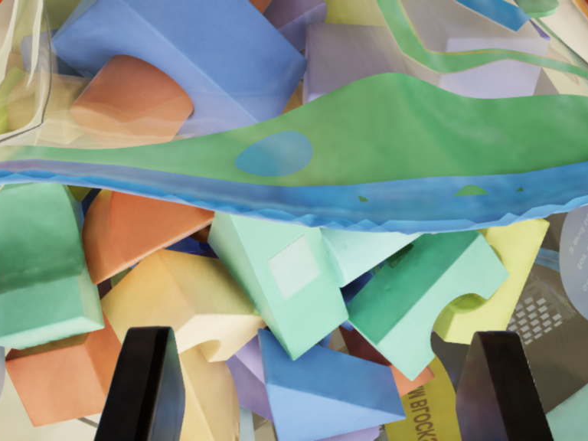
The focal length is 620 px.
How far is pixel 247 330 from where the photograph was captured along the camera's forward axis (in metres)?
0.305

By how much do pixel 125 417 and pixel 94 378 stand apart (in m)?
0.192

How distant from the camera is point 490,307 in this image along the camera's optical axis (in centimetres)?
32.5

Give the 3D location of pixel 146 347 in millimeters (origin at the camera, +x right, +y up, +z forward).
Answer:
(-23, -20, 96)

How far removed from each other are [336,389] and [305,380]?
0.065 feet

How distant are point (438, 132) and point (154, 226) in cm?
14.6

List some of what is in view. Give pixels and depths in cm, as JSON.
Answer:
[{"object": "green foam triangular block", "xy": [300, 292], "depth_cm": 28.4}, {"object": "small green arch", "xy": [426, 283], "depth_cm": 29.5}, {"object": "blue foam triangular block", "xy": [319, 378], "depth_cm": 30.3}]

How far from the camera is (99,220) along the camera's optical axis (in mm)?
248

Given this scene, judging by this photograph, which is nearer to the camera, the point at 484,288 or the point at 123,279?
the point at 123,279

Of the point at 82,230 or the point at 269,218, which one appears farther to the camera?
the point at 82,230

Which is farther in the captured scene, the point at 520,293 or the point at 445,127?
the point at 520,293

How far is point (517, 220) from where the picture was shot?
119 millimetres

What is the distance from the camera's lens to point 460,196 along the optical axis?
0.395 ft

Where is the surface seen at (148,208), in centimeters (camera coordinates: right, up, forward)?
(-5.9, 0.5, 24.9)

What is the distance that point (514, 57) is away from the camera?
0.180m

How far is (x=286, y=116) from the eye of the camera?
0.493ft

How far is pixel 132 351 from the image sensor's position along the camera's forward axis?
95 mm

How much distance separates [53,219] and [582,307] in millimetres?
241
